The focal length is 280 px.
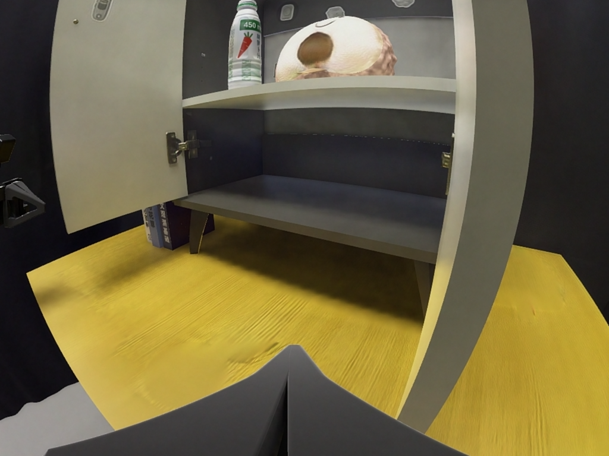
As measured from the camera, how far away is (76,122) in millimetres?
297

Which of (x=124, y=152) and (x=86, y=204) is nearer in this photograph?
(x=86, y=204)

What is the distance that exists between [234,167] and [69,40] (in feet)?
1.566

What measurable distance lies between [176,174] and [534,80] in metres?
0.899

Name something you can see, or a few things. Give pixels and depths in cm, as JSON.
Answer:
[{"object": "blue grey book", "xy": [151, 211], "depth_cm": 56.9}, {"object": "white plastic bottle", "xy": [247, 69], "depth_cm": 43.3}]

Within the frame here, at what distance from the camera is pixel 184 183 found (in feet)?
1.668

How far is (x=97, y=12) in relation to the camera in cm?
25.5

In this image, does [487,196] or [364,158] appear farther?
[364,158]

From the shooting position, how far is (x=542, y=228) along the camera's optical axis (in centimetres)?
56.9

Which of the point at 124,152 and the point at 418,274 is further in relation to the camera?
the point at 124,152

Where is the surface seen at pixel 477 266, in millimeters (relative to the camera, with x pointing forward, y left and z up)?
(62, -45, -10)

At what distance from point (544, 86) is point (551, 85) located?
0.080 feet

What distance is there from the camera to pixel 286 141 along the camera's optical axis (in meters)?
0.687

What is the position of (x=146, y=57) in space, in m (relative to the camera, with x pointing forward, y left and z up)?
(0.364, 0.276, 0.298)

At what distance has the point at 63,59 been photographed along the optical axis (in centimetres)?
24.3

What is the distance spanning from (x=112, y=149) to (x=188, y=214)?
0.900ft

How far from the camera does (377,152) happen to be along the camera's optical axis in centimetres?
57.9

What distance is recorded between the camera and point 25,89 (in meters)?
0.540
